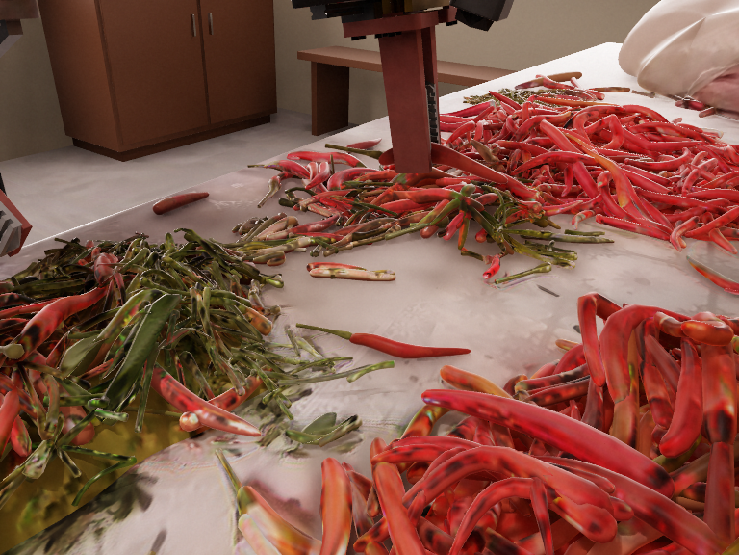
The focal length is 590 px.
<question>Where along the depth axis is the green stems located at (259, 229), counting from the camera?</question>
<answer>43.1 cm</answer>
<question>Please verify whether the lens is less than 49 cm from the spot at (439, 360). Write 1 for yes and 0 for no.</question>
<answer>1</answer>
<question>which is deeper the spot at (590, 238) or the red chili located at (443, 156)</question>
<answer>the spot at (590, 238)</answer>
